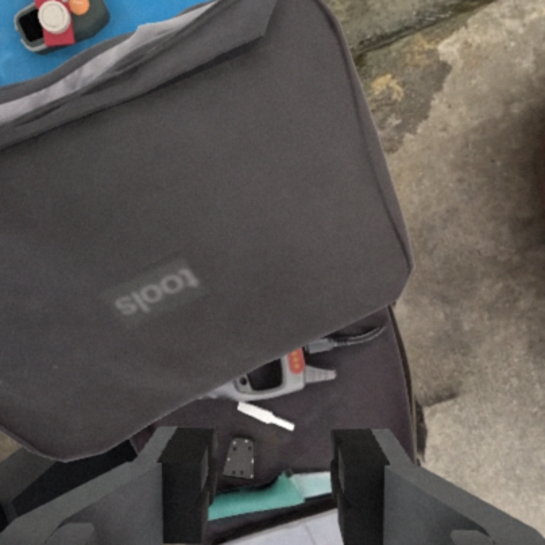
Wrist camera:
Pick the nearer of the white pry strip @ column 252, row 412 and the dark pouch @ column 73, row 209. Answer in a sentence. Depth-wise, of the white pry strip @ column 252, row 412 and the dark pouch @ column 73, row 209, the nearer is the dark pouch.
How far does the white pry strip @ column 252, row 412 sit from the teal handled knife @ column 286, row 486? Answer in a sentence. The actual distance between the teal handled knife @ column 286, row 486 and the white pry strip @ column 252, row 412 is close to 6.6 cm.
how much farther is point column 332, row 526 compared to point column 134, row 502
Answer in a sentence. Taking point column 134, row 502 as the reference, point column 332, row 526 is farther away by 21.0 cm.
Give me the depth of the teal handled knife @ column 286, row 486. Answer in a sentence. Along the camera's viewing axis, the teal handled knife @ column 286, row 486 is 26.6 cm out.
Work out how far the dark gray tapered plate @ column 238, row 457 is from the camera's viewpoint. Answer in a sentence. The dark gray tapered plate @ column 238, row 457 lies at roughly 27.5 cm from the camera.
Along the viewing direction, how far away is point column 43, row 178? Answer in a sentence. Along the camera's viewing axis, point column 43, row 178 is 11.3 cm out.
